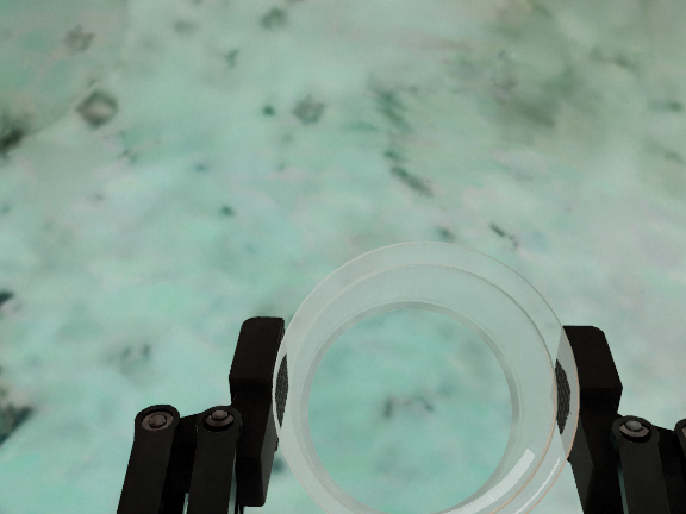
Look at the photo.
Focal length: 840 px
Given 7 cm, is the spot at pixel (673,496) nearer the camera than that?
No
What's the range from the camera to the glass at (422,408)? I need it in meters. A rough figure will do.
0.14 m
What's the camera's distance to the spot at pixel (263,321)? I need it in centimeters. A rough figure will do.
16 cm
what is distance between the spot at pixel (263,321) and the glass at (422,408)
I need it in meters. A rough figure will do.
0.04 m
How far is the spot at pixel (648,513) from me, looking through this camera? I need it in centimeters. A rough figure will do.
12 cm
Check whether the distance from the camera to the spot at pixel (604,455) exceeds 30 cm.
No
